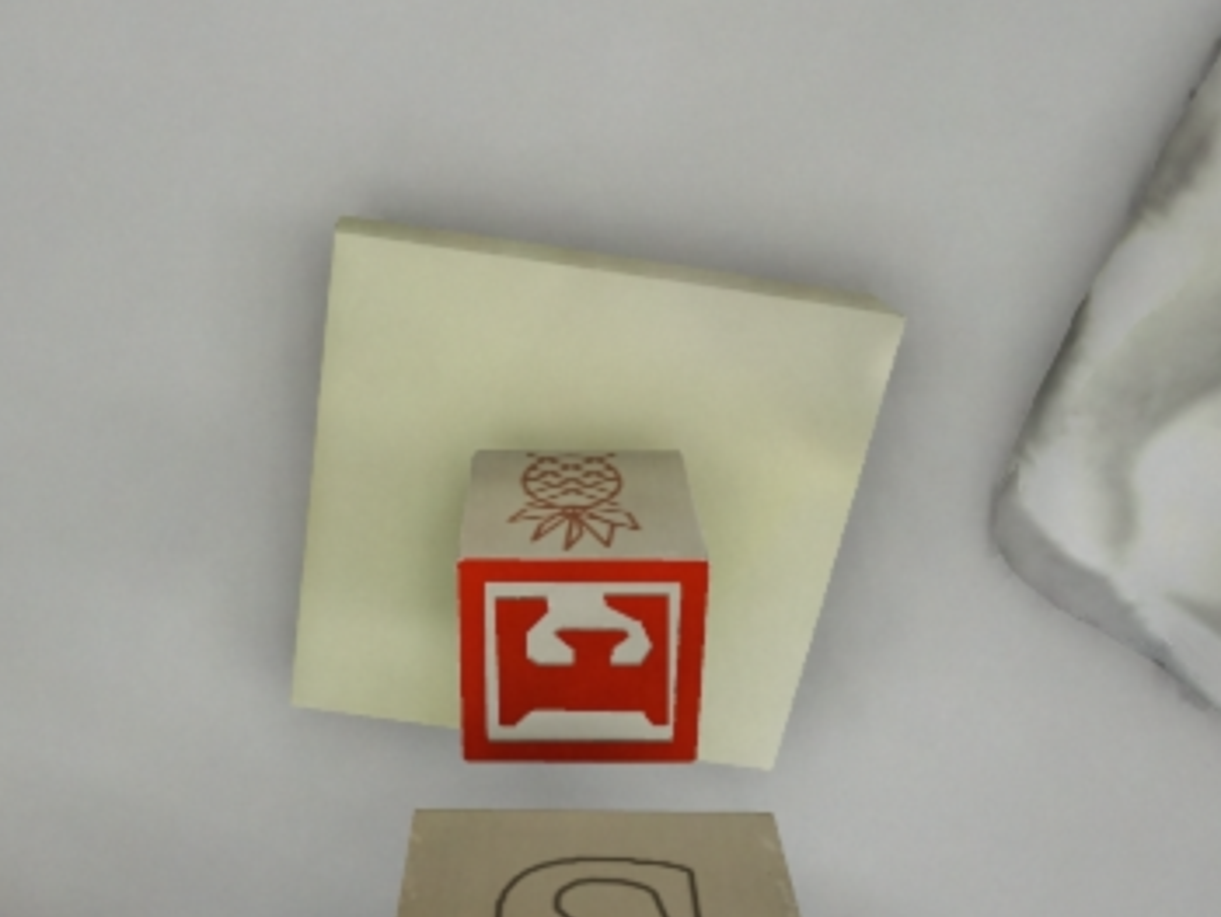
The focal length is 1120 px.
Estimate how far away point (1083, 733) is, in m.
0.191
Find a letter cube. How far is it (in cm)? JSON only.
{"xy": [542, 660], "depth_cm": 13.4}
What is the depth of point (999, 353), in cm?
16.4
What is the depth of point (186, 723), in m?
0.191
